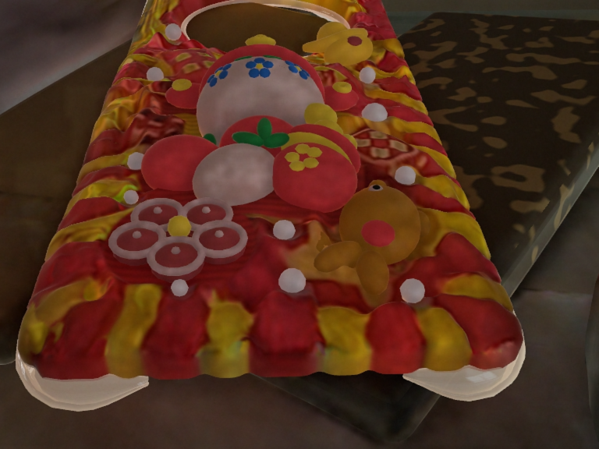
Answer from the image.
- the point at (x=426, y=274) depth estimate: 103 millimeters.
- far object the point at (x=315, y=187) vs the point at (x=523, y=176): The point at (x=523, y=176).
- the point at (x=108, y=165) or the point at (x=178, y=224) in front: The point at (x=178, y=224).
